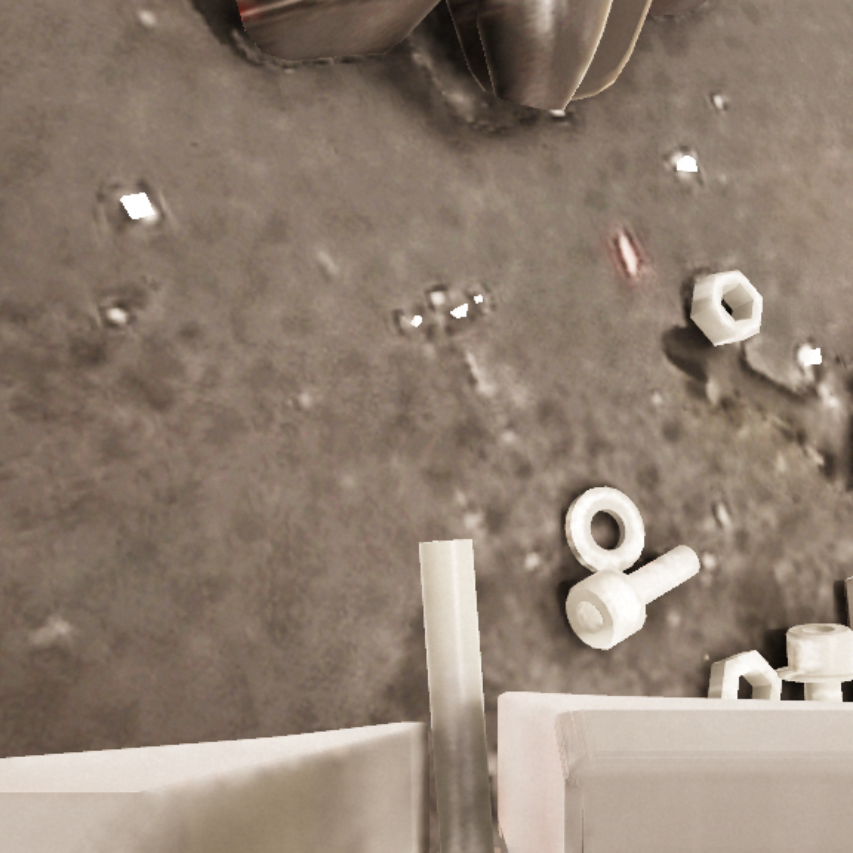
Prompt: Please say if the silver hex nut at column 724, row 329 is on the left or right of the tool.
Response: Right

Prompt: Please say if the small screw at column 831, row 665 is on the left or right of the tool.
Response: Right

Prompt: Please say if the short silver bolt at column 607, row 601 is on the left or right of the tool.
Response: Right

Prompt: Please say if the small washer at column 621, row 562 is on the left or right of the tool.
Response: Right

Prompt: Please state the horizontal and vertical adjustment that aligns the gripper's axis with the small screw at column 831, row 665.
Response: Right: 1.9 inches; down: 0.5 inches

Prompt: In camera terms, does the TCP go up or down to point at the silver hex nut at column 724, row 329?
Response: Up

